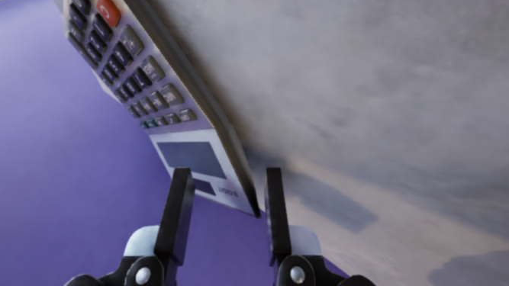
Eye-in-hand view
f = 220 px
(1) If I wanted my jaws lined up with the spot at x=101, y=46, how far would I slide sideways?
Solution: Estimate: 6.6 centimeters to the left.
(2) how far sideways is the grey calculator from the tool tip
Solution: Around 2.3 centimeters to the left.
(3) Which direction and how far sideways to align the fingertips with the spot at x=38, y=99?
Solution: About 22.7 centimeters to the left.
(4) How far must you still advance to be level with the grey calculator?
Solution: 1.7 centimeters forward.
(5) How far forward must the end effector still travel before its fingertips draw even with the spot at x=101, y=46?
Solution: Roughly 4.5 centimeters ahead of the tips.
